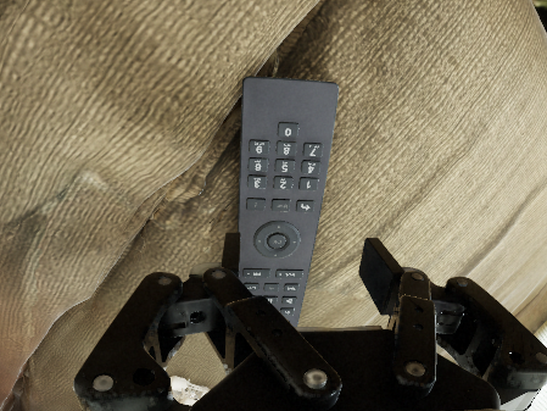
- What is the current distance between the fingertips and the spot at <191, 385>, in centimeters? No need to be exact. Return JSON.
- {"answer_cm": 16}
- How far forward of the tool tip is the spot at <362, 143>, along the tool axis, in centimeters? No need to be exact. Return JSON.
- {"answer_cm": 4}
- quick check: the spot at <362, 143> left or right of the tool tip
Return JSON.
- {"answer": "right"}
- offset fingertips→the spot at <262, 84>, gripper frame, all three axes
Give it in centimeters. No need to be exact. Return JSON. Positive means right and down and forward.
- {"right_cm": -2, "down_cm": -8, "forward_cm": 1}
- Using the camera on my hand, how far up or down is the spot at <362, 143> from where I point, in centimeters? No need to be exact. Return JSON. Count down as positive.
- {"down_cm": -5}
